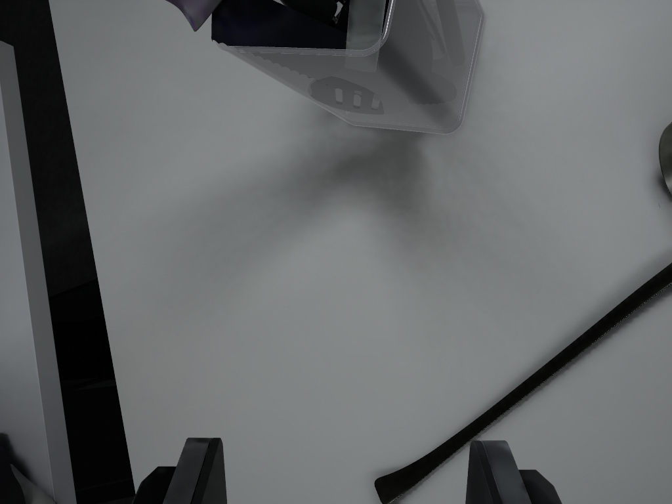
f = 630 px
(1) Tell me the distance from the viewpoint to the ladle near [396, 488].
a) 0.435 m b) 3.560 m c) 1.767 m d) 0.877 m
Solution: a
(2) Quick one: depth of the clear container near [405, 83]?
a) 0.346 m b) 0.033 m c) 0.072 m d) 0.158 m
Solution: a
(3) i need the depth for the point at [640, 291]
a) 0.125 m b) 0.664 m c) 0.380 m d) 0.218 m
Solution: c
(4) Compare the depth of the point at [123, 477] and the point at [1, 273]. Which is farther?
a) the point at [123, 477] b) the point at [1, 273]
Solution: a
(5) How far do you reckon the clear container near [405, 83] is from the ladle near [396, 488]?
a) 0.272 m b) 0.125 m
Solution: a
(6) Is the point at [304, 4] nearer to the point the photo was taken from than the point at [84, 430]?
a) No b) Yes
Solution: b
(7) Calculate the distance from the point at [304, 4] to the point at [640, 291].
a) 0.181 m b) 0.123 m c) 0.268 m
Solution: c
